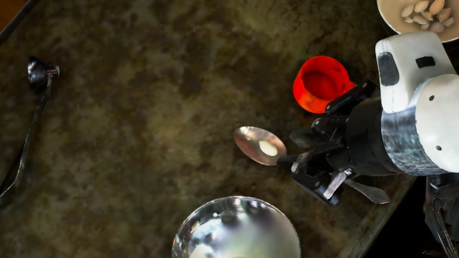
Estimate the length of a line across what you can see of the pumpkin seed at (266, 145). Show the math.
Real size ≈ 2.1 cm
Endpoints: (261, 140), (275, 155)
Size in the image = √((275 − 261)² + (155 − 140)²) = 21 px
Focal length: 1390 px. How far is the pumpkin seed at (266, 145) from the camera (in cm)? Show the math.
Depth = focal length × real size ÷ size in the image = 1390 × 2.1 ÷ 21 = 139.0 cm
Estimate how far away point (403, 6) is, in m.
1.50
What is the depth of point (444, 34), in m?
1.49
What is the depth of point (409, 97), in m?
1.22
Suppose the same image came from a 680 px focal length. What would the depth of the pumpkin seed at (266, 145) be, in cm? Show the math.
Depth = focal length × real size ÷ size in the image = 680 × 2.1 ÷ 21 = 68.0 cm
